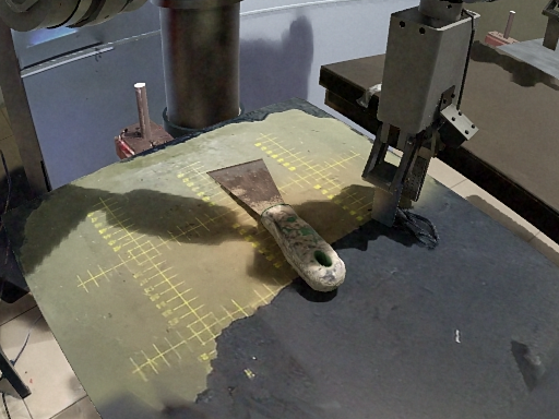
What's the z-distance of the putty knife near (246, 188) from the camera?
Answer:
around 51.9 centimeters
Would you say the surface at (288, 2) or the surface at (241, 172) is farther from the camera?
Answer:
the surface at (288, 2)
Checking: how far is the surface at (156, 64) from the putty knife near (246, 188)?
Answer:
around 72.5 centimeters
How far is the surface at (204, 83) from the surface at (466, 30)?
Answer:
around 51.1 centimeters
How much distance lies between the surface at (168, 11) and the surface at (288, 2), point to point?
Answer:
around 60.1 centimeters
